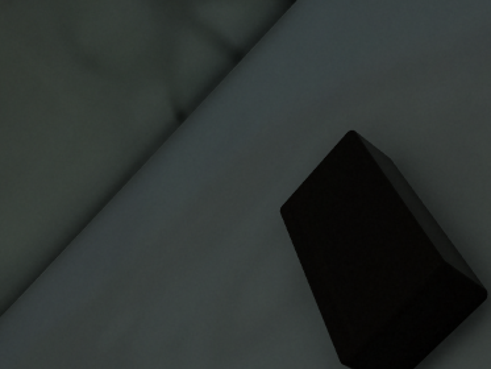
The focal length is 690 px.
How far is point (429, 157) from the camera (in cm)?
16.5
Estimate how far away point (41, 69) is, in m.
0.281
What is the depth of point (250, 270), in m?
0.201
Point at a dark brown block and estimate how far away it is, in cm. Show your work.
Location: (362, 295)
Opposite edges: (315, 300), (431, 215)
Size in pixels = sqrt((431 - 315)^2 + (300 - 215)^2) = 144 px
Physical size: about 3.0 cm
Distance from the camera = focal length * physical size / size in pixels = 690 * 3.0 / 144 = 14.4 cm
